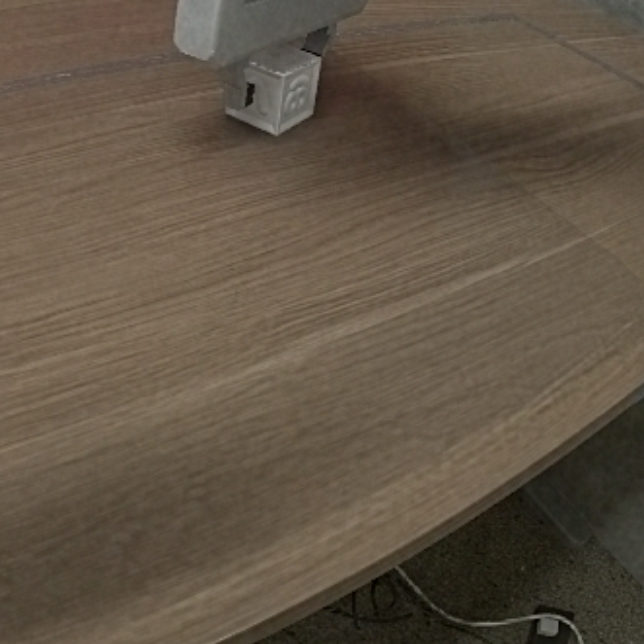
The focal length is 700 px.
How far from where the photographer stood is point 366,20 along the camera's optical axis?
0.730 meters

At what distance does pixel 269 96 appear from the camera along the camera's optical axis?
19.21 inches

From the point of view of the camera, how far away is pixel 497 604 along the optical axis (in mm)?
1221

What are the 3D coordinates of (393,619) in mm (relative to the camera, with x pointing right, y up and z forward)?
(129, -532, 1162)

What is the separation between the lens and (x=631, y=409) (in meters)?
1.180

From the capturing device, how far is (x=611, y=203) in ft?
1.679

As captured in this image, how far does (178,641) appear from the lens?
0.783 ft

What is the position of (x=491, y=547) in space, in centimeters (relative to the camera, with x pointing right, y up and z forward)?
(33.3, -45.3, 131.1)

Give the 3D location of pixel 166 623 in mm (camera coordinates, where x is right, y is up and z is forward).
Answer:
(-57, -115, 243)

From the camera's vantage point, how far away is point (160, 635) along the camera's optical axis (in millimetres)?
239

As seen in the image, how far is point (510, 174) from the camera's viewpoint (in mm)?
519

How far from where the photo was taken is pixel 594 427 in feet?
1.180
